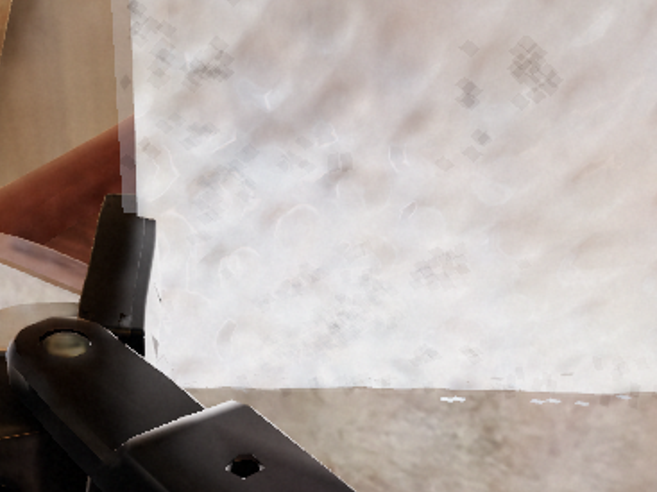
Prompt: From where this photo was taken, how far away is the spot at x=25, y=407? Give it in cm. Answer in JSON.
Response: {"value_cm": 11.8}

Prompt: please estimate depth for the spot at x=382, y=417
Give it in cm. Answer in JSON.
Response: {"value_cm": 31.1}

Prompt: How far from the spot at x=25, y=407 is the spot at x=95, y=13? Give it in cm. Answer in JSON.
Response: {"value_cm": 79.9}

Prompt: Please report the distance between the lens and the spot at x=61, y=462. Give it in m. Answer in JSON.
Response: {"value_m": 0.117}

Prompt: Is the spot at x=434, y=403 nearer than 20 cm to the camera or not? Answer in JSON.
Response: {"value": false}

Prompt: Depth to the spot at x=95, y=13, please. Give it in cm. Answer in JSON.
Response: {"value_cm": 88.3}

